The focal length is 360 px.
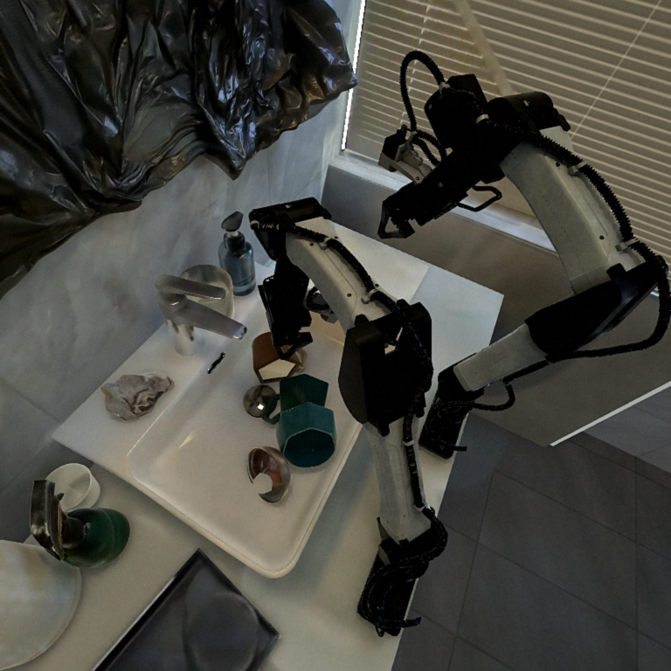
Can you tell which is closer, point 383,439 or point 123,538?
point 383,439

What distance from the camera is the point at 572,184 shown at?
1.287ft

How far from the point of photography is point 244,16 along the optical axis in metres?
0.50

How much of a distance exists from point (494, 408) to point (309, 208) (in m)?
0.44

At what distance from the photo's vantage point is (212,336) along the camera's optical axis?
27.31 inches

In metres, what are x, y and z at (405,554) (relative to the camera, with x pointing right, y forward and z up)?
(0.093, 0.483, -0.290)

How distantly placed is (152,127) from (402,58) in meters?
0.69

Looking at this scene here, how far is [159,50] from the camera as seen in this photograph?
42.6 centimetres

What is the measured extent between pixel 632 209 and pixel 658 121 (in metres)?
0.20

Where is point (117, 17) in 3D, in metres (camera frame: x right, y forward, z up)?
(-0.222, 0.370, 0.323)

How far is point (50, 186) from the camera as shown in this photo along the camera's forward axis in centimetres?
37.5

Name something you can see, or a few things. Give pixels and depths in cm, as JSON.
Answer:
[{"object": "crumpled glossy sheet", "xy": [39, 137], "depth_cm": 34.6}, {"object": "dark teal container", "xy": [313, 441], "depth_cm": 67.3}]

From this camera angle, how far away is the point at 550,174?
398 millimetres

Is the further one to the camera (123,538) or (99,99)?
(123,538)

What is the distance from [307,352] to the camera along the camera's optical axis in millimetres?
801

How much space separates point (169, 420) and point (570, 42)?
1.06 meters

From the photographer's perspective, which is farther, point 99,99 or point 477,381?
point 477,381

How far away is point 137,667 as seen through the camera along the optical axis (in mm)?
510
